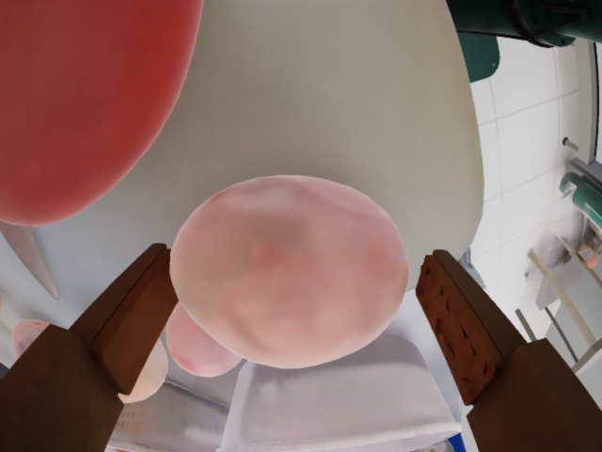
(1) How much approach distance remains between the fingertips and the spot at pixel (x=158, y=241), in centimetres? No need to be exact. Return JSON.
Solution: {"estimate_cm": 2}
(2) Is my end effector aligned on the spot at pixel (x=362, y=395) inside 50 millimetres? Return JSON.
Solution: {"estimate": false}
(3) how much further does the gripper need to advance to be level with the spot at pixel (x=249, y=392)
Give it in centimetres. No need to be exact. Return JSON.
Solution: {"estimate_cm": 4}
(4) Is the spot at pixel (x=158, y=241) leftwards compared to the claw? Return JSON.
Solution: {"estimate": true}
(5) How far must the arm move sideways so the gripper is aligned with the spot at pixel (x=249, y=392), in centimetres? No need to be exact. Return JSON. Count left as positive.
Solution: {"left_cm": 3}
